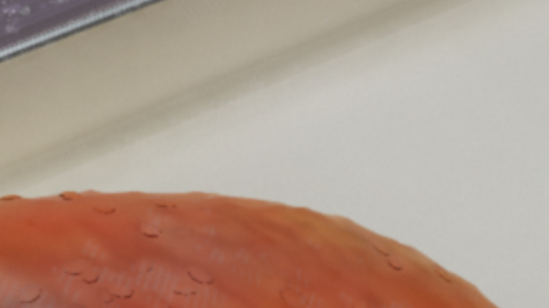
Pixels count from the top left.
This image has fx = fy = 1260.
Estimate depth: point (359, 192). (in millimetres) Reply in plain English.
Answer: The estimated depth of point (359, 192) from the camera is 237 millimeters.
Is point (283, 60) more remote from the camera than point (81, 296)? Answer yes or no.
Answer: yes
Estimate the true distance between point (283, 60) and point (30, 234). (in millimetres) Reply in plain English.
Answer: distance from point (283, 60) to point (30, 234) is roughly 143 millimeters
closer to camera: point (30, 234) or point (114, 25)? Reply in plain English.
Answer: Of point (30, 234) and point (114, 25), the shallower in depth is point (30, 234).
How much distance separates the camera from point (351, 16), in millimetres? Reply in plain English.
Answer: The depth of point (351, 16) is 255 millimeters.
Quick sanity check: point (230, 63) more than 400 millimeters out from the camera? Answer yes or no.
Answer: no
